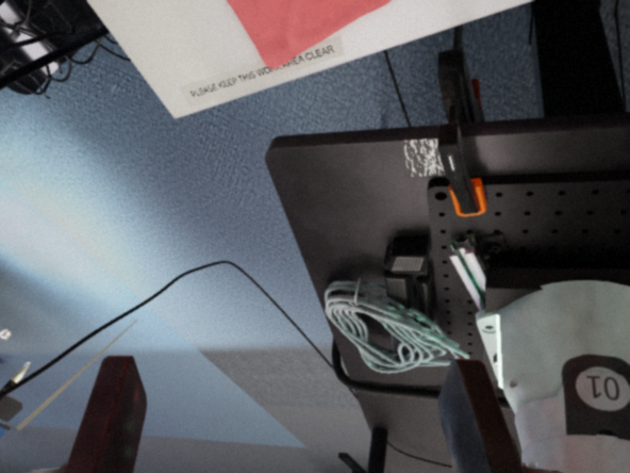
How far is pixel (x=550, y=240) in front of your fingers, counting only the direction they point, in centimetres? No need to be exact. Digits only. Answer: 29
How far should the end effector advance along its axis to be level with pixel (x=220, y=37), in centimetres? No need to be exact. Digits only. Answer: 39
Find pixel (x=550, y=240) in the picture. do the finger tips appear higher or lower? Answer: Lower
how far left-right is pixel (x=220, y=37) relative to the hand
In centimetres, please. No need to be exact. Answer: 6 to the left
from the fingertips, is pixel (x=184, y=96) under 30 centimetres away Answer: No
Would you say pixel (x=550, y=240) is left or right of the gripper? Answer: right
